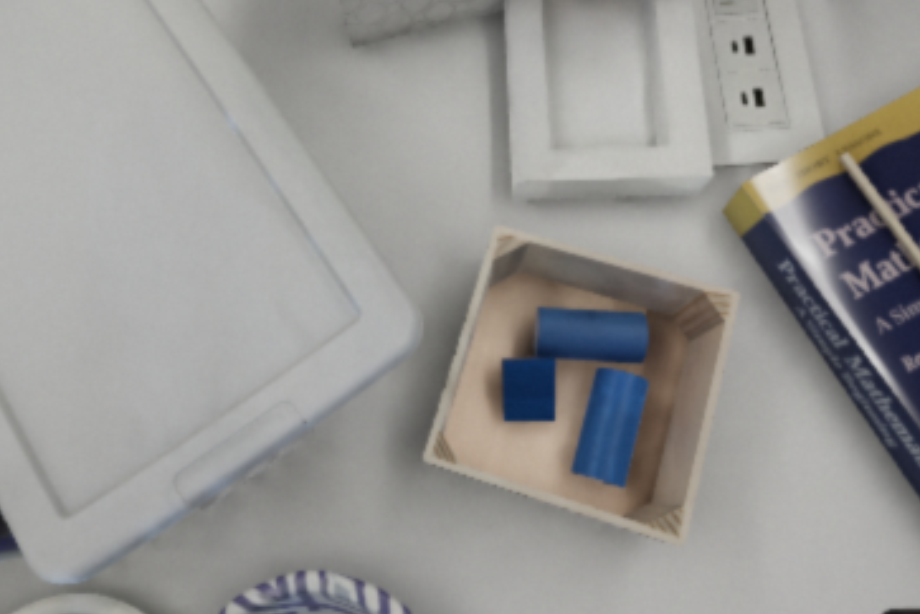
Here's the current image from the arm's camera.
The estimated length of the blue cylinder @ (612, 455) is 6cm.
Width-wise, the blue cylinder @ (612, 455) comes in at 3cm.
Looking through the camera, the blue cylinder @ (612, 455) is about 37cm away.
